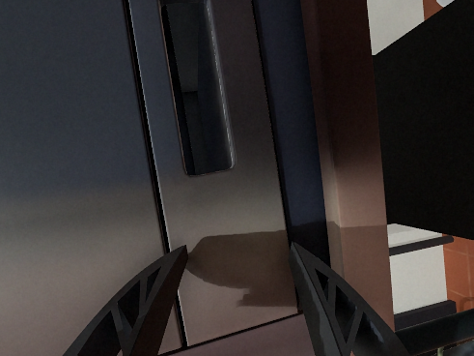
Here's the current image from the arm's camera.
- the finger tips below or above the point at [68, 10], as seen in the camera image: below
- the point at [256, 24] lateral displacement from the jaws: right 11 mm
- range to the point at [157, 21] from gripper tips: 127 mm
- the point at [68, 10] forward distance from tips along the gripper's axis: 62 mm
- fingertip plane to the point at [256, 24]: 86 mm
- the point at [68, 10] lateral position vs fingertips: left 82 mm
